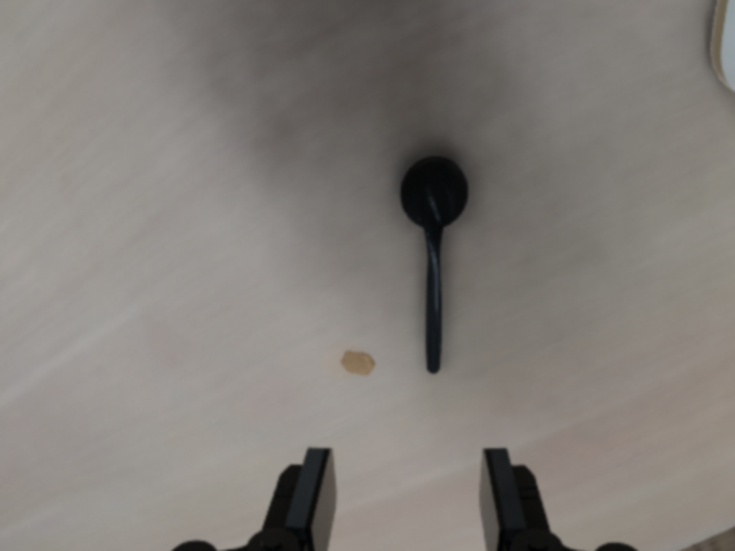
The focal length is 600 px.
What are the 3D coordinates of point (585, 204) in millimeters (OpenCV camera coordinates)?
(101, -35, 267)

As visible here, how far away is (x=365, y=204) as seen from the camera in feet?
0.899

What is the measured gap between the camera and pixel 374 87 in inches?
9.83

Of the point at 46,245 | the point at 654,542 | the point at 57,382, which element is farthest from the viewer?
the point at 654,542

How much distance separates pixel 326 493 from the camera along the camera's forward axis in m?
0.156

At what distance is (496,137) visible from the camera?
25.6 centimetres

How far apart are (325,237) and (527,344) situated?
11.8cm

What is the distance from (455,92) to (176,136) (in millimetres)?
126

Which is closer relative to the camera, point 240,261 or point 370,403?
point 240,261

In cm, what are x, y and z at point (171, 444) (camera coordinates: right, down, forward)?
(-12.2, 10.1, 34.8)

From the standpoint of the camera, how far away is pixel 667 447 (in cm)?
33.1

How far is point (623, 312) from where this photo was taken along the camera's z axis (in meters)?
0.290

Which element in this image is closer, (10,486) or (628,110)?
(628,110)

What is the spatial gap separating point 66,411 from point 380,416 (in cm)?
20.0

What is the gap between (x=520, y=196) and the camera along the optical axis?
10.52 inches

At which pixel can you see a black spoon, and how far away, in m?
(424, 199), 0.269 m

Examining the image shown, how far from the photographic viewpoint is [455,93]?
24.9 cm

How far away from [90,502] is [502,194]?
348 mm
